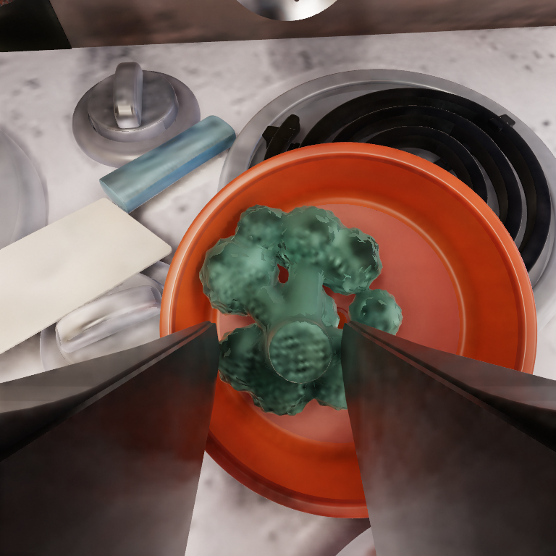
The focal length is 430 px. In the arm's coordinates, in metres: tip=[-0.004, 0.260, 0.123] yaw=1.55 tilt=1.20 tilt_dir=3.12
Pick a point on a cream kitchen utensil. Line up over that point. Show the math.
Cream kitchen utensil: pixel (33, 299)
Going straight down, the gripper lands at: (278, 363)
Gap right in the picture ~ -0.076 m
Gap up in the picture ~ 0.019 m
Picture right, in the arm's axes = (cos(yaw), sin(yaw)) = (cos(1.55), sin(1.55)) = (0.021, 1.000)
Picture up, in the arm's axes = (-sin(yaw), cos(yaw)) = (-1.000, 0.021)
Move = gap right * picture right + gap up * picture up = -0.076 * (0.021, 1.000) + 0.019 * (-1.000, 0.021) = (-0.021, -0.076) m
Goal = tip + move = (-0.004, 0.260) + (-0.021, -0.076) = (-0.025, 0.184) m
Length of the move = sqrt((-0.021)**2 + (-0.076)**2) = 0.079 m
Already lined up (within 0.02 m)? 0.079 >= 0.02, so no
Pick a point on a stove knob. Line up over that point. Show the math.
Stove knob: pixel (119, 106)
Going straight down, the gripper lands at: (278, 363)
Gap right in the picture ~ -0.061 m
Gap up in the picture ~ 0.099 m
Picture right, in the arm's axes = (cos(yaw), sin(yaw)) = (cos(1.55), sin(1.55)) = (0.021, 1.000)
Picture up, in the arm's axes = (-sin(yaw), cos(yaw)) = (-1.000, 0.021)
Move = gap right * picture right + gap up * picture up = -0.061 * (0.021, 1.000) + 0.099 * (-1.000, 0.021) = (-0.100, -0.059) m
Goal = tip + move = (-0.004, 0.260) + (-0.100, -0.059) = (-0.104, 0.201) m
Length of the move = sqrt((-0.100)**2 + (-0.059)**2) = 0.116 m
Already lined up (within 0.02 m)? 0.116 >= 0.02, so no
